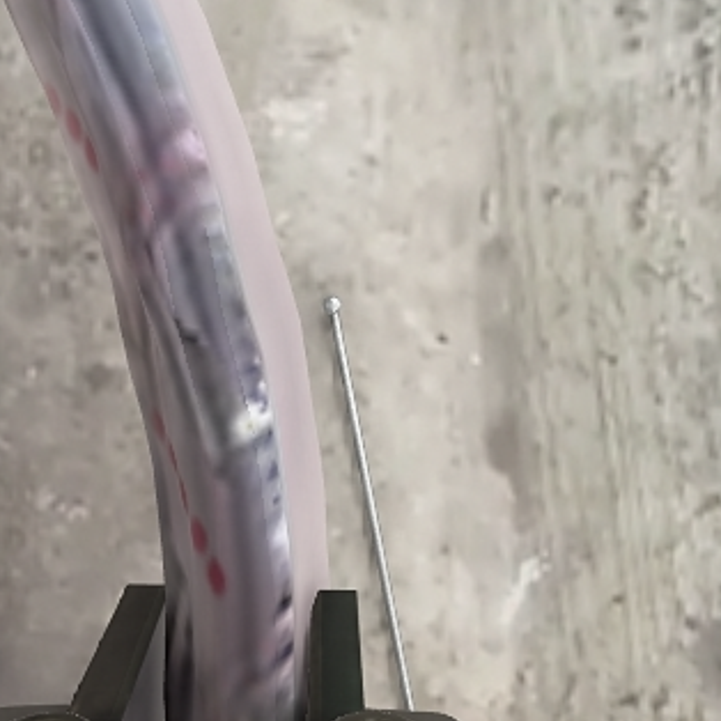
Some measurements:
- Is the thin metal rod at pixel 366,481 further back in the scene than the spot at pixel 127,47? Return a boolean.
- true
- Distance between the thin metal rod at pixel 366,481 and the spot at pixel 81,79 please
Answer in cm.
- roughly 19.1cm
- The spot at pixel 127,47 from the spot at pixel 148,150, distance? Answer in cm.
- roughly 1.1cm
- Please report the distance between the lens and the spot at pixel 81,79. Answer in cm.
- roughly 11.7cm
- In three-dimensional space, how far apart are the spot at pixel 120,256 and the spot at pixel 70,132? Answer in cm.
- roughly 1.6cm
- Estimate, in the real 3D scene, the distance from the spot at pixel 216,464 to the spot at pixel 21,26. Answer in cm.
- roughly 5.8cm
